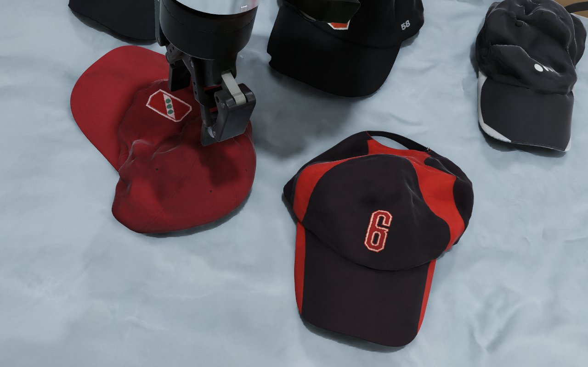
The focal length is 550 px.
Estimate depth: the dark grey cap @ x=511, y=44.
approx. 0.73 m

Please report how much more distance separates the camera from the spot at x=376, y=12 than from the spot at x=175, y=36.
approx. 0.30 m

From where the camera stands, is the spot at x=353, y=240 or the spot at x=105, y=77 closer?
the spot at x=353, y=240

Range to the spot at x=110, y=197?
approx. 0.61 m

Which sits further from the lens, the spot at x=518, y=108 or the spot at x=549, y=320?
the spot at x=518, y=108

Please determine how far apart the spot at x=353, y=240 and the dark grey cap @ x=511, y=44 are.
approx. 0.37 m

How distant is the spot at x=376, y=12 from the spot at x=518, y=108?
approx. 0.22 m

